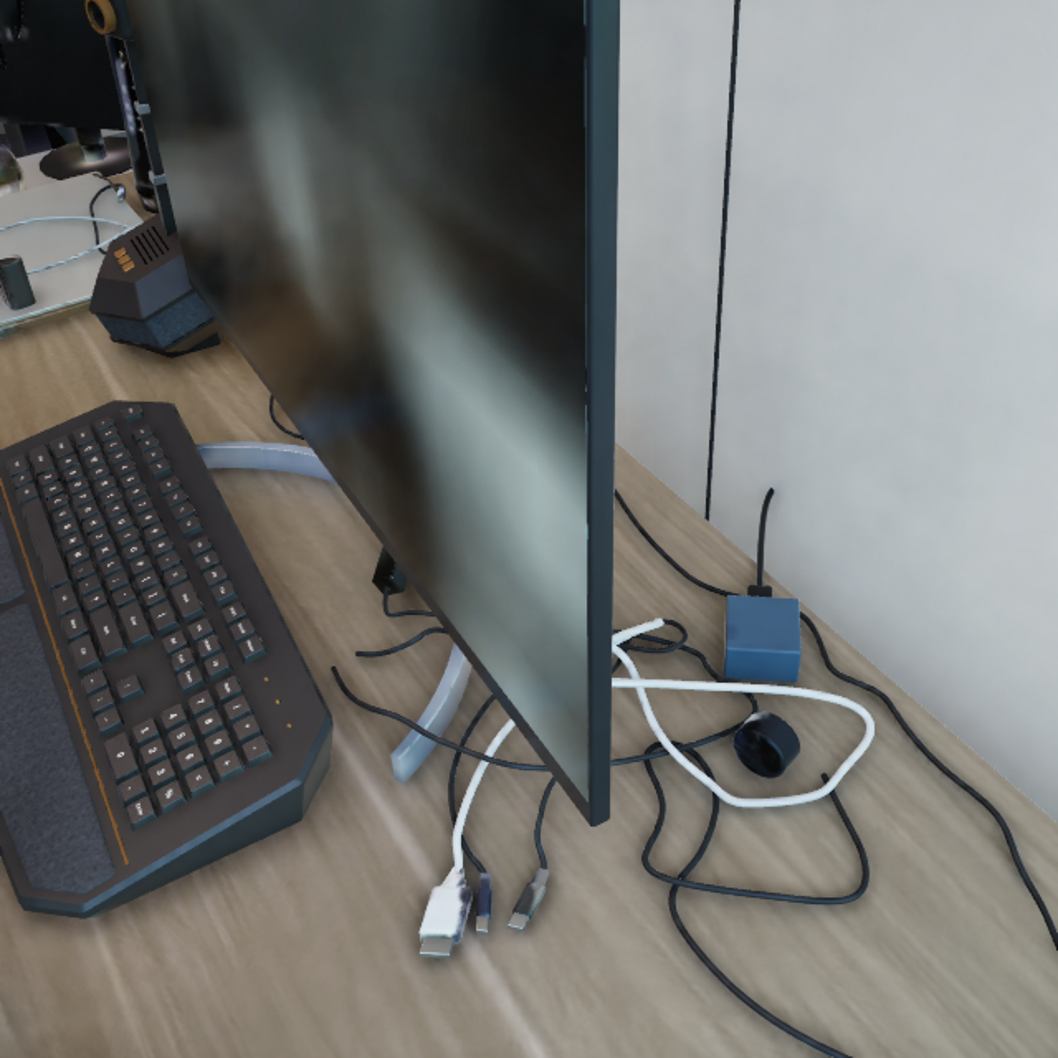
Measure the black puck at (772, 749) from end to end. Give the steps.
True size ≈ 3.8 cm
Endpoints: (744, 722), (789, 766)
Apparent size = sqrt((789 - 744)^2 + (766 - 722)^2) = 63 px
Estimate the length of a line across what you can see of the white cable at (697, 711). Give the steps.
True size ≈ 15.3 cm
Endpoints: (617, 677), (844, 775)
Apparent size = sqrt((844 - 617)^2 + (775 - 677)^2) = 247 px
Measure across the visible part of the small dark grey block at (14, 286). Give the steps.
True size ≈ 5.4 cm
Endpoints: (4, 256), (22, 309)
Apparent size = sqrt((22 - 4)^2 + (309 - 256)^2) = 56 px
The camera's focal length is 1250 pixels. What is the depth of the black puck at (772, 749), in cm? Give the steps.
Distance = focal length * true size / apparent size = 1250 * 3.8 / 63 = 75.4 cm
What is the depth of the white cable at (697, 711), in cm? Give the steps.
Distance = focal length * true size / apparent size = 1250 * 15.3 / 247 = 77.4 cm
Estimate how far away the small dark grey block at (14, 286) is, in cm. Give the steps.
Distance = focal length * true size / apparent size = 1250 * 5.4 / 56 = 120.5 cm
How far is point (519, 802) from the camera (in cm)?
77.9
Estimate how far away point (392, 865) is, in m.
0.747
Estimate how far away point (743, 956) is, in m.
0.690
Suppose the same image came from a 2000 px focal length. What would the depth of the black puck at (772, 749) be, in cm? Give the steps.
Distance = focal length * true size / apparent size = 2000 * 3.8 / 63 = 120.6 cm
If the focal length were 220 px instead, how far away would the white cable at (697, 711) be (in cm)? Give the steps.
Distance = focal length * true size / apparent size = 220 * 15.3 / 247 = 13.6 cm
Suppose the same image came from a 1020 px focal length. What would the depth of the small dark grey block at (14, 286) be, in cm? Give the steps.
Distance = focal length * true size / apparent size = 1020 * 5.4 / 56 = 98.4 cm
